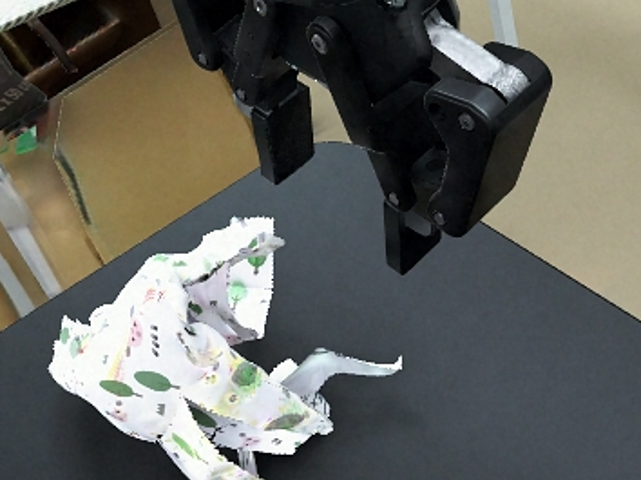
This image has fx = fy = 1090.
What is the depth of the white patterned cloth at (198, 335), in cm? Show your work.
Physical size: about 12.6 cm
Edges: (138, 271), (299, 445)
Size in pixels = sqrt((299 - 138)^2 + (445 - 271)^2) = 237 px
Depth = focal length * physical size / size in pixels = 1090 * 12.6 / 237 = 57.9 cm
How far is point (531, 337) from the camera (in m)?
0.60
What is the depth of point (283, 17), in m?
0.32
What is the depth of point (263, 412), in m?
0.56
